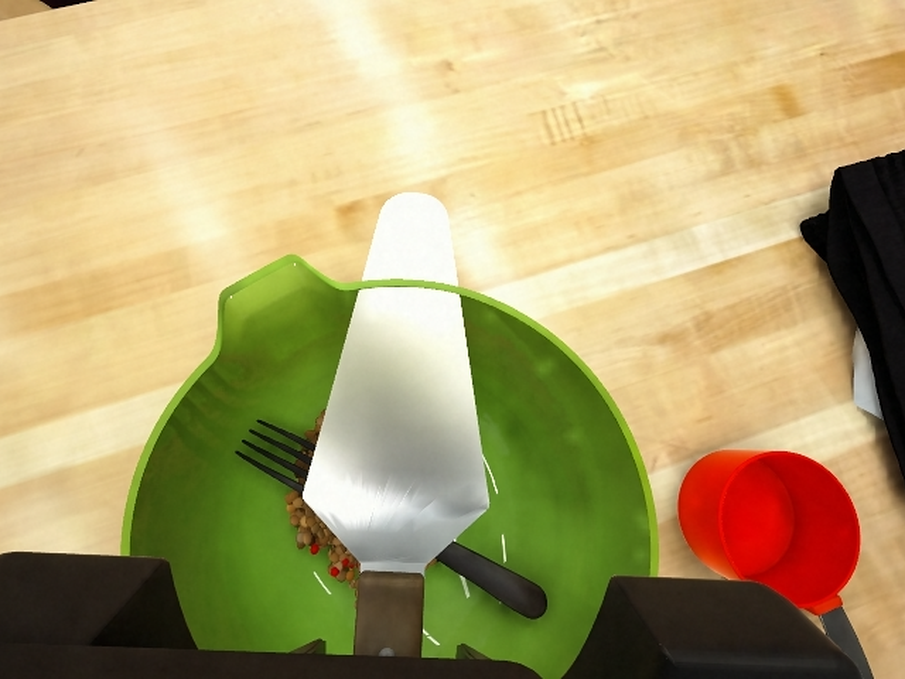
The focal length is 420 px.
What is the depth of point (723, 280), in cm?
26.7
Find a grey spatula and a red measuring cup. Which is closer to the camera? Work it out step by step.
Grey spatula: at (406, 485), depth ≈ 13.9 cm
Red measuring cup: at (785, 522), depth ≈ 24.2 cm
Depths: 13.9 < 24.2
Closer to the camera: grey spatula
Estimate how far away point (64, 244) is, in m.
0.249
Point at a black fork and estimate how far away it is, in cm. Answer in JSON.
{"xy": [463, 562], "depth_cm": 19.4}
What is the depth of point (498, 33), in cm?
28.7
